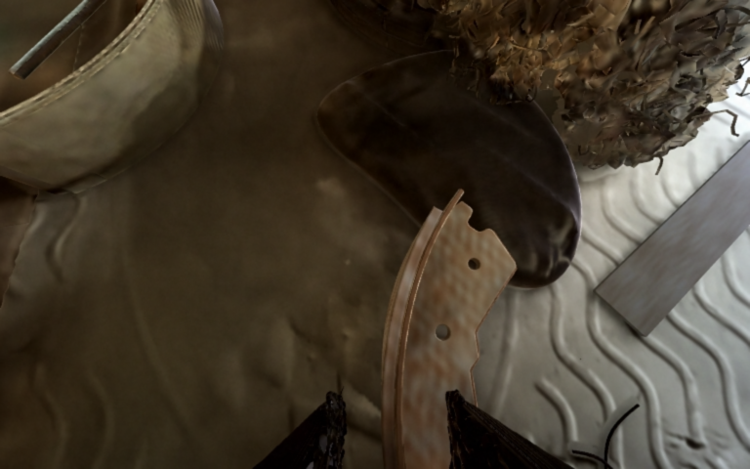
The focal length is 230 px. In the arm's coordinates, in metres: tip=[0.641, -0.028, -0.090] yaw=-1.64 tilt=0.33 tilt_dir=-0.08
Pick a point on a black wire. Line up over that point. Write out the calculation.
Black wire: pixel (614, 427)
Where the gripper would land: (393, 411)
Error right in the picture ≈ 0.092 m
Error up in the picture ≈ -0.016 m
Picture right, in the arm's axes = (cos(yaw), sin(yaw)) = (cos(-1.64), sin(-1.64)) = (-0.069, -0.998)
Picture up, in the arm's axes = (-sin(yaw), cos(yaw)) = (0.998, -0.069)
Move = error right × picture right + error up × picture up = 0.092 × (-0.069, -0.998) + (-0.016) × (0.998, -0.069) = (-0.022, -0.091) m
Target = tip + move = (0.641, -0.028) + (-0.022, -0.091) = (0.619, -0.119) m
Distance to move = √((-0.022)² + (-0.091)²) = 0.094 m
Lined up before moving (within 0.02 m)? 0.094 ≥ 0.02, so no
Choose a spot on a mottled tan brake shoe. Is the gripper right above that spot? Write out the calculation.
Mottled tan brake shoe: pixel (430, 290)
Where the gripper would land: (393, 411)
Error right in the picture ≈ 0.014 m
Error up in the picture ≈ 0.037 m
Picture right, in the arm's axes = (cos(yaw), sin(yaw)) = (cos(-1.64), sin(-1.64)) = (-0.069, -0.998)
Picture up, in the arm's axes = (-sin(yaw), cos(yaw)) = (0.998, -0.069)
Move = error right × picture right + error up × picture up = 0.014 × (-0.069, -0.998) + 0.037 × (0.998, -0.069) = (0.036, -0.017) m
Target = tip + move = (0.641, -0.028) + (0.036, -0.017) = (0.677, -0.045) m
Distance to move = √(0.036² + (-0.017)²) = 0.040 m
Lined up (within 0.02 m)? 0.040 ≥ 0.02, so no
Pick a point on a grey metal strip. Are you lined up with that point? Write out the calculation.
Grey metal strip: pixel (658, 282)
Where the gripper would land: (393, 411)
Error right in the picture ≈ 0.129 m
Error up in the picture ≈ 0.043 m
Picture right, in the arm's axes = (cos(yaw), sin(yaw)) = (cos(-1.64), sin(-1.64)) = (-0.069, -0.998)
Picture up, in the arm's axes = (-sin(yaw), cos(yaw)) = (0.998, -0.069)
Move = error right × picture right + error up × picture up = 0.129 × (-0.069, -0.998) + 0.043 × (0.998, -0.069) = (0.034, -0.132) m
Target = tip + move = (0.641, -0.028) + (0.034, -0.132) = (0.675, -0.160) m
Distance to move = √(0.034² + (-0.132)²) = 0.136 m
Lined up (within 0.02 m)? 0.136 ≥ 0.02, so no
